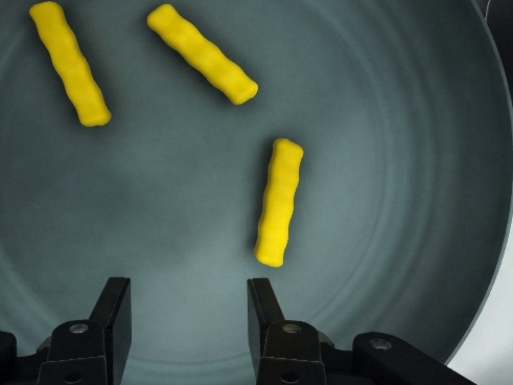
> alignment move for the yellow stick at (287, 170)? Round it.
Go 4 cm to the right and 4 cm up.
> alignment move for point (339, 204)? Round it.
Go 6 cm to the right and 2 cm up.
> alignment move for point (363, 177)? Round it.
Go 8 cm to the right and 3 cm up.
> Teleop check — nudging the hand 10 cm forward, would it still be short of the yellow stick at (287, 170)? Write 1 for yes and 0 for no.
0
> How much further along its pointing direction must the tool tip go to reach the level of point (363, 177)? Round it.
Roughly 6 cm.
